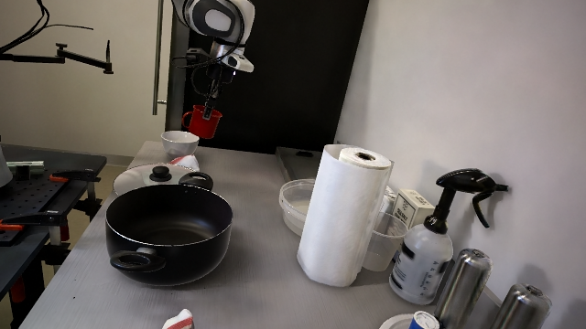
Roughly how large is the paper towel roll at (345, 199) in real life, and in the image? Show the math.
Actual span: about 30.2 cm
Edges: (320, 283), (361, 148)
Span in the image = sqrt((361 - 320)^2 + (283 - 148)^2) = 141 px
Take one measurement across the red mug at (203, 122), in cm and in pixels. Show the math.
Actual span: about 10.1 cm
Edges: (184, 114), (215, 127)
Span in the image = sqrt((215 - 184)^2 + (127 - 114)^2) = 34 px
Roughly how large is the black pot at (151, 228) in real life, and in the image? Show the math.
Actual span: about 25.1 cm
Edges: (108, 251), (233, 214)
Span in the image = sqrt((233 - 108)^2 + (251 - 214)^2) = 130 px
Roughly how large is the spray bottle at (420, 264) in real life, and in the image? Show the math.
Actual span: about 16.2 cm
Edges: (406, 300), (433, 232)
Span in the image = sqrt((433 - 406)^2 + (300 - 232)^2) = 73 px
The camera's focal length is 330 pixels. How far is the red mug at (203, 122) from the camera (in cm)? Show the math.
Depth = focal length * actual span / span in the image = 330 * 10.1 / 34 = 98.0 cm
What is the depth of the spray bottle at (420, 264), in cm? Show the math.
Depth = focal length * actual span / span in the image = 330 * 16.2 / 73 = 73.2 cm
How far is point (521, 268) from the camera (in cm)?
58.5
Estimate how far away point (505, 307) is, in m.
0.467
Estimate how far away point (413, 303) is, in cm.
71.2
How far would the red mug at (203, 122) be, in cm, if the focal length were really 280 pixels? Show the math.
Depth = focal length * actual span / span in the image = 280 * 10.1 / 34 = 83.2 cm
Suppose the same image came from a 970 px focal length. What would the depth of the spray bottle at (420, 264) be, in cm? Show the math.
Depth = focal length * actual span / span in the image = 970 * 16.2 / 73 = 215.3 cm
